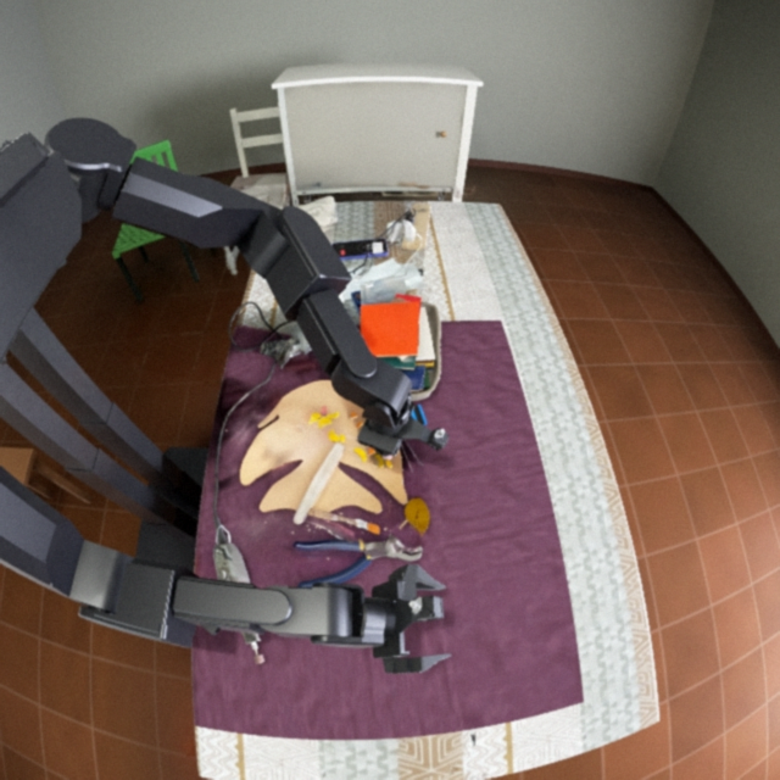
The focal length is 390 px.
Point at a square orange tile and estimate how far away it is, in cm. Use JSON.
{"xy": [399, 319], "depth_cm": 86.9}
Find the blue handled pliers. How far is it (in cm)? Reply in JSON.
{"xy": [384, 550], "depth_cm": 64.8}
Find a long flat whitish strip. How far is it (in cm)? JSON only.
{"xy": [301, 516], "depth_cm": 67.8}
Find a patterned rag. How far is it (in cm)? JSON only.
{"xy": [299, 339], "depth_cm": 87.9}
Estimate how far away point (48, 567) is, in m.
0.277
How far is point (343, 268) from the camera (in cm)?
59.5
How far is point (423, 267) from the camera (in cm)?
108.3
